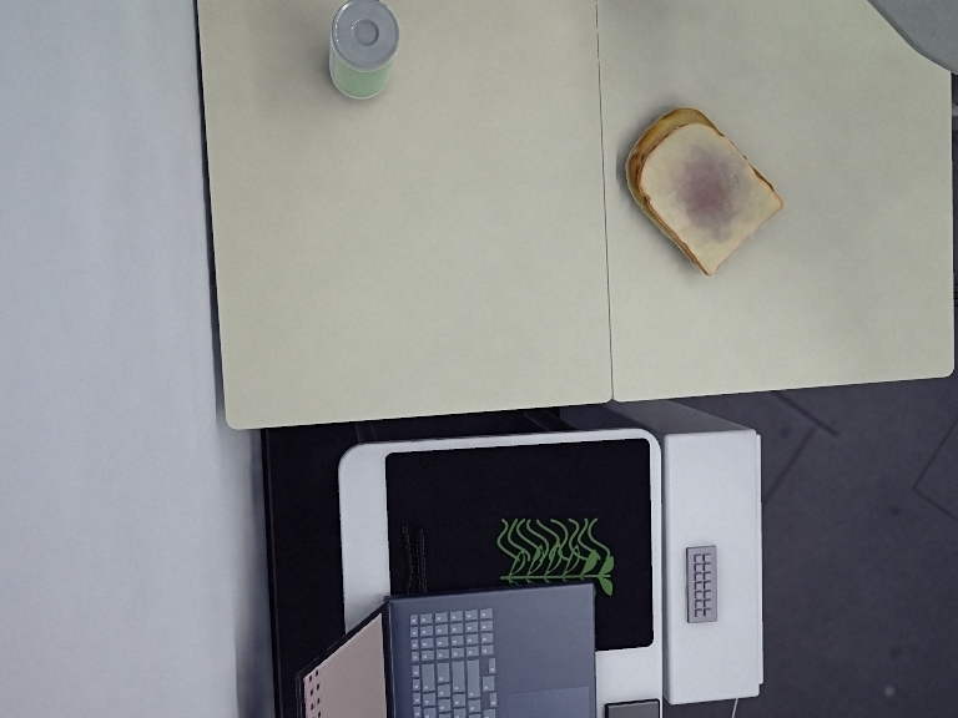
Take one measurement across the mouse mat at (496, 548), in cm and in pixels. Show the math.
Physical span ≈ 33.5 cm
Edges: (389, 553), (652, 543)
Apparent span = √((652 − 389)² + (553 − 543)²) = 263 px
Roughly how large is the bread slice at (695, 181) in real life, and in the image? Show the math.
Physical span ≈ 13.7 cm
Edges: (660, 140), (744, 239)
Apparent span = √((744 − 660)² + (239 − 140)²) = 130 px
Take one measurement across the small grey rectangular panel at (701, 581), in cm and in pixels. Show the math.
Physical span ≈ 10.1 cm
Edges: (701, 545), (701, 622)
Apparent span = 622 − 545 = 77 px
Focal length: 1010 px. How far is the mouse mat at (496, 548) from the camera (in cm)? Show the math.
Depth = focal length × physical span ÷ apparent span = 1010 × 33.5 ÷ 263 = 128.7 cm
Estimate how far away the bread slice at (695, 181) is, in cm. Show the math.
Depth = focal length × physical span ÷ apparent span = 1010 × 13.7 ÷ 130 = 106.4 cm
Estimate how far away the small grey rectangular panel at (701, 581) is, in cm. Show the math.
Depth = focal length × physical span ÷ apparent span = 1010 × 10.1 ÷ 77 = 132.5 cm
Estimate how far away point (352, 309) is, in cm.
104.6
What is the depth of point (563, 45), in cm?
105.9
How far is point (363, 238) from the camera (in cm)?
104.2
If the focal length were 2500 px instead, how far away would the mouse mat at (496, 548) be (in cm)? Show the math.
Depth = focal length × physical span ÷ apparent span = 2500 × 33.5 ÷ 263 = 318.4 cm
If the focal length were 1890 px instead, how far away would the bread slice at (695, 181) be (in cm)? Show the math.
Depth = focal length × physical span ÷ apparent span = 1890 × 13.7 ÷ 130 = 199.2 cm
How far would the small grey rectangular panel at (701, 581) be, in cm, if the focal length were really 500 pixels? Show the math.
Depth = focal length × physical span ÷ apparent span = 500 × 10.1 ÷ 77 = 65.6 cm
